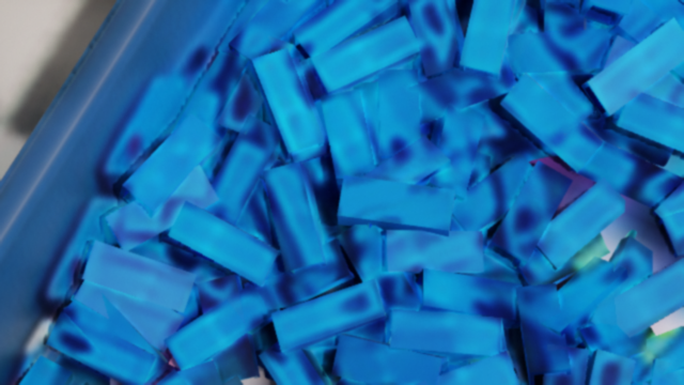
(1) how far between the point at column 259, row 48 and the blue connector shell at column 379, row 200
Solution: 4.8 centimetres
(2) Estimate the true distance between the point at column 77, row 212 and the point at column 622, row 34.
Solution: 12.4 centimetres
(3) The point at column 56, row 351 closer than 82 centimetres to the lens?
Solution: yes
